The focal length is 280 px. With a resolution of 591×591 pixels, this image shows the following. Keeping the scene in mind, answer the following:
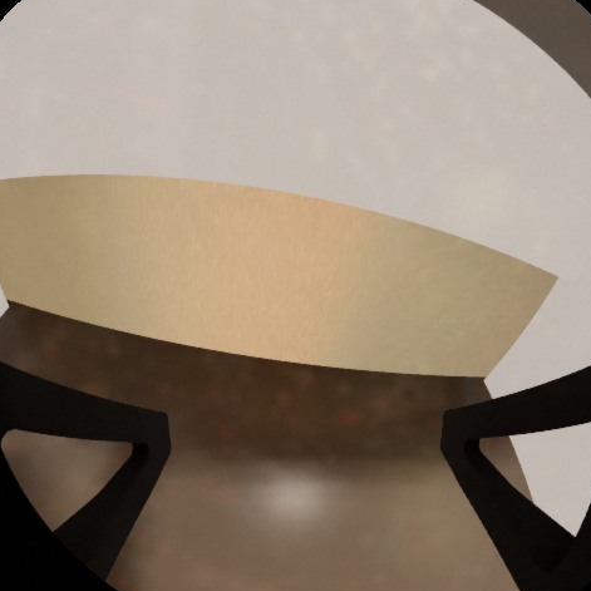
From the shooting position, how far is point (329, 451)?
450mm

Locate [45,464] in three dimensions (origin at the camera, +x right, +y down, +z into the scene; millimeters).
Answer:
(-428, 287, 278)

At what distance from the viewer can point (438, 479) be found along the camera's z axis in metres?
0.41

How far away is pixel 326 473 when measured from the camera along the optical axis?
0.41 m

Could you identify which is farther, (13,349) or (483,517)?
(13,349)

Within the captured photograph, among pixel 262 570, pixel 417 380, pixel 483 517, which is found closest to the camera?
pixel 483 517

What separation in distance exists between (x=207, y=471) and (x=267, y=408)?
0.556 feet

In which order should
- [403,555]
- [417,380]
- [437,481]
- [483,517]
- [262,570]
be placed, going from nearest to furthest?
[483,517] < [262,570] < [403,555] < [437,481] < [417,380]

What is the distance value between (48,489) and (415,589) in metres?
0.61

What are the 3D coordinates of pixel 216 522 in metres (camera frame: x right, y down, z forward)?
(-0.119, 0.339, 0.311)

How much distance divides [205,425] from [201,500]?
13.8 centimetres

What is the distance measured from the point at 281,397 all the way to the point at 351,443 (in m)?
0.17

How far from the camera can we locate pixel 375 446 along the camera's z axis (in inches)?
18.51

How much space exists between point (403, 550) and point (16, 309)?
104.7 cm

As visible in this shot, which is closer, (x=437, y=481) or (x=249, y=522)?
(x=249, y=522)

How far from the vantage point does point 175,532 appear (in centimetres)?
28.0

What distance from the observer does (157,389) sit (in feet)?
1.56

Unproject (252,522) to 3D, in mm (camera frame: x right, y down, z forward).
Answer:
(-66, 343, 323)

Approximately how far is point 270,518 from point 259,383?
271 millimetres

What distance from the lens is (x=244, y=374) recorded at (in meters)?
0.56

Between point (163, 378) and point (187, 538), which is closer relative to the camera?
point (187, 538)

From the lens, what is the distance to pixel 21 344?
43.7 cm

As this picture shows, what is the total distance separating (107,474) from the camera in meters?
0.32
